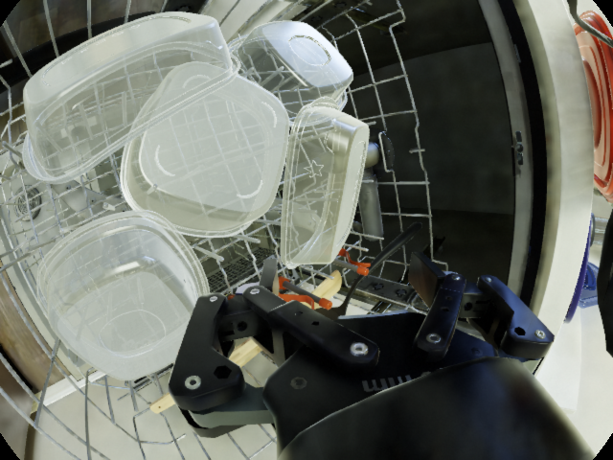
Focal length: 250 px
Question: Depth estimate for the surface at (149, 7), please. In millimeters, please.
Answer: 528 mm

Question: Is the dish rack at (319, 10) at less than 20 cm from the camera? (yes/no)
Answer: No

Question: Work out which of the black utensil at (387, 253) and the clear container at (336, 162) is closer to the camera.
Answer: The clear container

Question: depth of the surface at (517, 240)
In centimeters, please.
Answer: 25.0 cm

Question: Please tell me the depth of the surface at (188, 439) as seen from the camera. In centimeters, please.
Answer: 33.5 cm

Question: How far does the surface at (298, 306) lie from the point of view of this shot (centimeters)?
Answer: 9.2 cm

